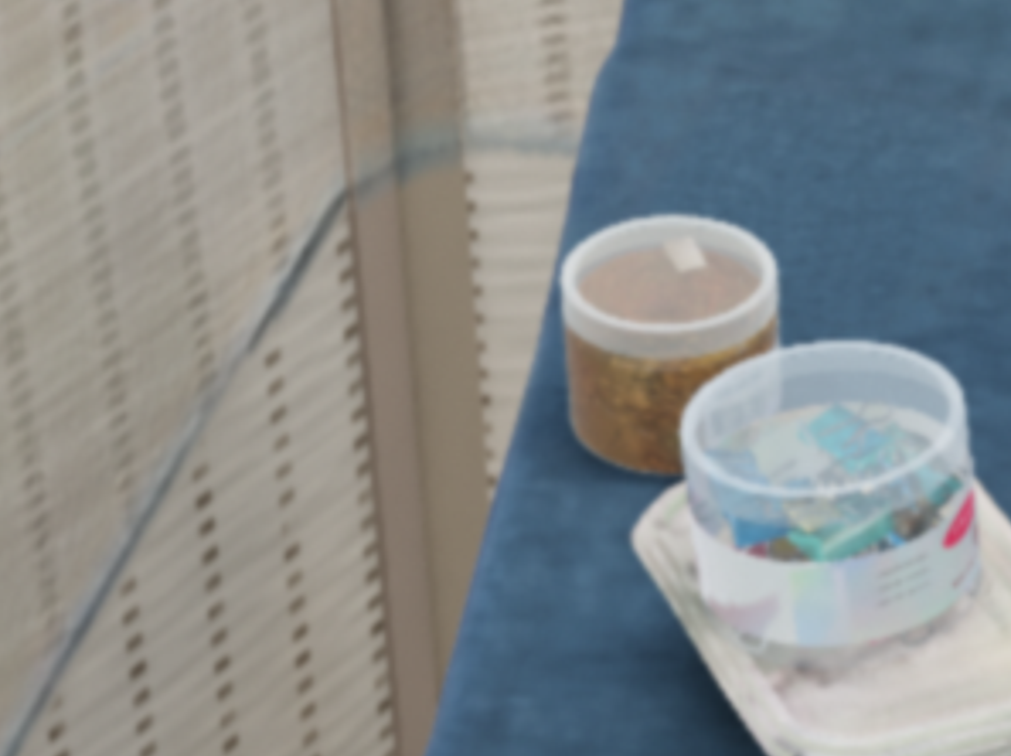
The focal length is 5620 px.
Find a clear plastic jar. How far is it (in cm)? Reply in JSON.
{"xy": [845, 573], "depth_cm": 190.4}
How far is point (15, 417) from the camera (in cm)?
260.8
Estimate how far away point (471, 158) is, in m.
2.799
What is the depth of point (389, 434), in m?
2.857
